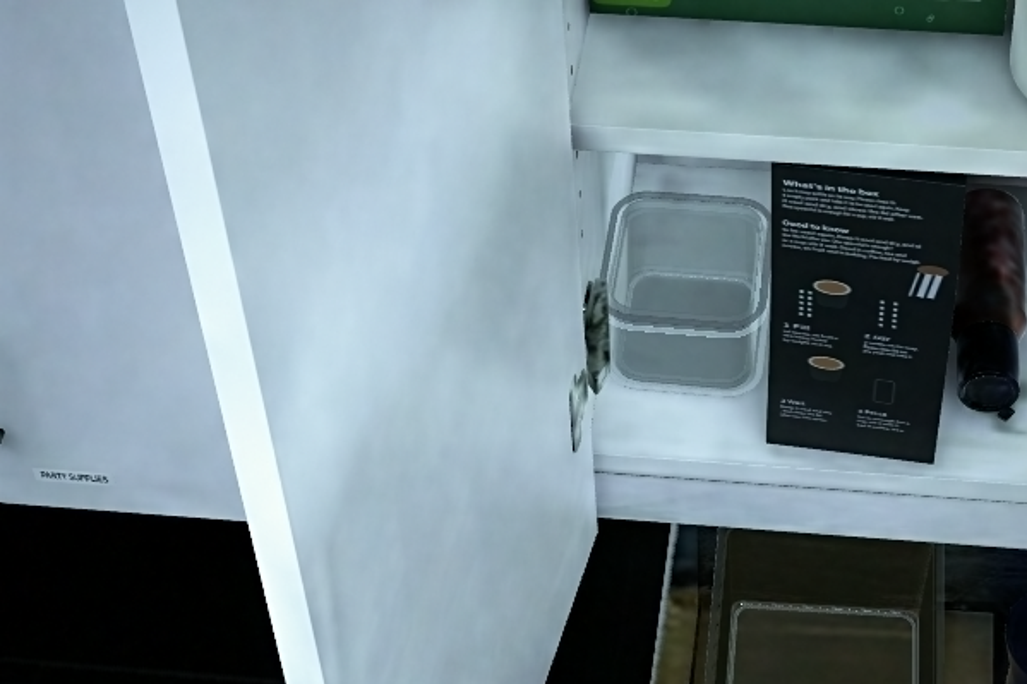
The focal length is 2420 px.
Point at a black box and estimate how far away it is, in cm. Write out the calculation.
Pixel: (825, 388)
Edge pixels: (770, 307), (953, 319)
Size in pixels = sqrt((953 - 770)^2 + (319 - 307)^2) = 183 px
True size: about 10.9 cm
Depth = focal length * true size / size in pixels = 2420 * 10.9 / 183 = 144.1 cm
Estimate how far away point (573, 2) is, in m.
1.346
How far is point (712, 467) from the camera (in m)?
1.544
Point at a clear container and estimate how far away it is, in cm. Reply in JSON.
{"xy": [666, 282], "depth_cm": 164.7}
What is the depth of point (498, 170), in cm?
119.6
